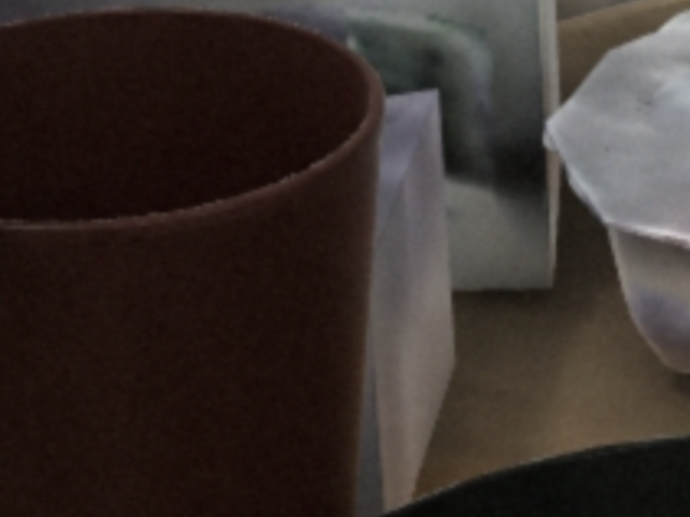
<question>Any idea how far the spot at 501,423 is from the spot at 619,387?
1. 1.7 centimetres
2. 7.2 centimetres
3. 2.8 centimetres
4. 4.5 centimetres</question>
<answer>3</answer>
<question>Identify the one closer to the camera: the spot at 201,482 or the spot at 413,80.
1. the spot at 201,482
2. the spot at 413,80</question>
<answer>1</answer>
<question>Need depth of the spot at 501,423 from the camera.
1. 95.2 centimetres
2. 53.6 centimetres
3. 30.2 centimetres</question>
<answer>1</answer>
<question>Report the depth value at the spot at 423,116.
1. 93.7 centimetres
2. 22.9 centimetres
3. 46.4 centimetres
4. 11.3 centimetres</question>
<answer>1</answer>
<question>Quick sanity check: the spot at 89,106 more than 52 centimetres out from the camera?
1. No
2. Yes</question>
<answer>2</answer>
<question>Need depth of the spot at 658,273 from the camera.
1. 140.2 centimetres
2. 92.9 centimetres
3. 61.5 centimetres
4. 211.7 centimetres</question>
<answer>2</answer>
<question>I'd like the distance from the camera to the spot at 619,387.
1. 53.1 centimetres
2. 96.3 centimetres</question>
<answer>2</answer>
